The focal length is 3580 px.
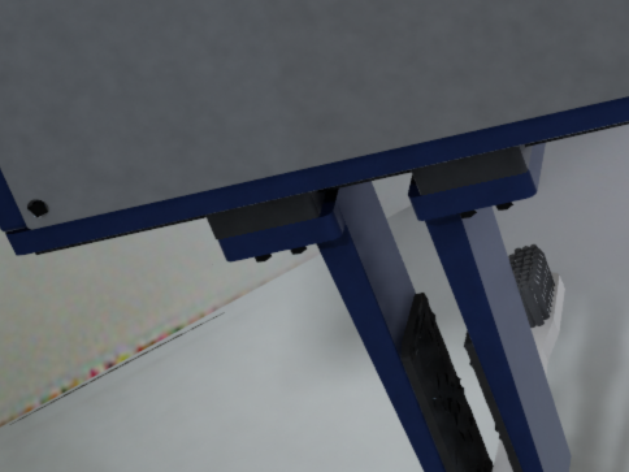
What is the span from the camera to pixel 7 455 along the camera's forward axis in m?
0.94

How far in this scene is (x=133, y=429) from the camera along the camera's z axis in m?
0.94

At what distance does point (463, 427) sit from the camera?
79.6 centimetres

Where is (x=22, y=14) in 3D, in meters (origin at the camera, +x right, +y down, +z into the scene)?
(-0.059, -0.044, 0.725)

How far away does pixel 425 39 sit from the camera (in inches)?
28.11

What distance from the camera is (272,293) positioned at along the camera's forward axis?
0.98 metres

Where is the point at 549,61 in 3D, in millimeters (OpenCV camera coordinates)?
(47, -35, 713)

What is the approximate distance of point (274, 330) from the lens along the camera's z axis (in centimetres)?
96.1

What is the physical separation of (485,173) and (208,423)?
0.21 m

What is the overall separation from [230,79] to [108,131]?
0.03 metres

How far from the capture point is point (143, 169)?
74.1cm

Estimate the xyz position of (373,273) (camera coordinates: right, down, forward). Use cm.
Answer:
(1.3, 0.8, 76.4)

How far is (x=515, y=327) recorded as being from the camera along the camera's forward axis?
0.78m

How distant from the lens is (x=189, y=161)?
738mm
